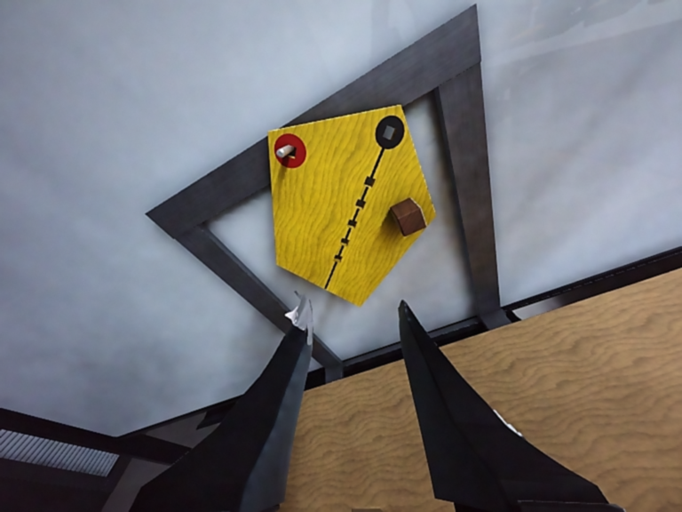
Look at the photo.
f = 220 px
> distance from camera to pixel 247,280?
0.25 m
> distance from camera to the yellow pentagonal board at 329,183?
0.18 m
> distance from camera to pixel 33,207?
0.20 m
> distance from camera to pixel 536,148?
0.20 m
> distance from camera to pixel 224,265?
0.23 m
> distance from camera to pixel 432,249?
0.25 m
